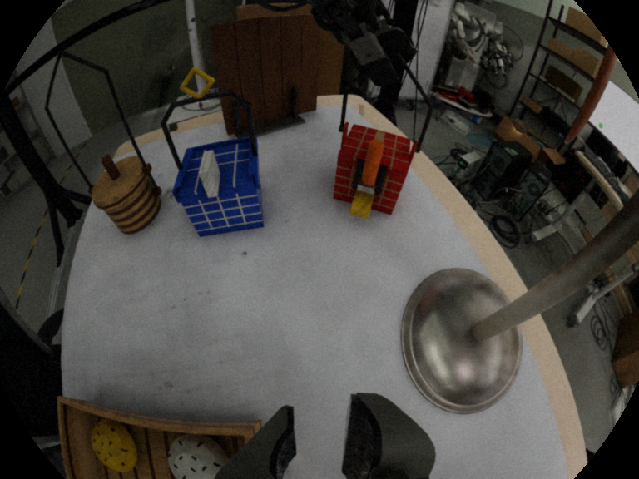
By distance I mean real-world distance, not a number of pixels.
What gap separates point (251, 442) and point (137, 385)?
0.171m

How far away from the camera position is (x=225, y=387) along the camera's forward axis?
0.513 feet

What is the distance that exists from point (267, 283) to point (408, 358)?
14.0cm

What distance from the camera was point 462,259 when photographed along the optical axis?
0.235 m

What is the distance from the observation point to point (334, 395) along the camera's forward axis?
0.521 feet

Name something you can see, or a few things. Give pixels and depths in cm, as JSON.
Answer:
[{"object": "blue basket", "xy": [215, 218], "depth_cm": 22.0}, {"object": "yellow speckled ball", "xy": [125, 430], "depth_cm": 10.2}, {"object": "peg", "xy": [374, 145], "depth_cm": 18.4}, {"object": "red basket", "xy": [354, 190], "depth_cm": 25.6}, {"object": "steel stand", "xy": [478, 318], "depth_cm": 18.1}, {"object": "round basket", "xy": [123, 192], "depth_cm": 19.1}]

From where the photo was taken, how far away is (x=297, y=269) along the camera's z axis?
0.223 metres

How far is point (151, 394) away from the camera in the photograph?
14.1cm

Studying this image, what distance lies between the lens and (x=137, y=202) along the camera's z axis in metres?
0.216

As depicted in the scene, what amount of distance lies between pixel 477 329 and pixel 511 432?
4.93 inches

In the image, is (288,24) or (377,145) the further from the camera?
(288,24)

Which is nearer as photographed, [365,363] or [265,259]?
[365,363]

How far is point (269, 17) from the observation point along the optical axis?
22.9cm

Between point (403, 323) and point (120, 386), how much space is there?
27.1 centimetres

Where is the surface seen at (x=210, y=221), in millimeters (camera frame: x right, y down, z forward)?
(-109, -18, 222)

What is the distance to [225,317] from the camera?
191 mm

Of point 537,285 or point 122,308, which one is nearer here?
point 537,285

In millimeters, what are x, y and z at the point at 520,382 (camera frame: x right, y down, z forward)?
(203, 144, 152)
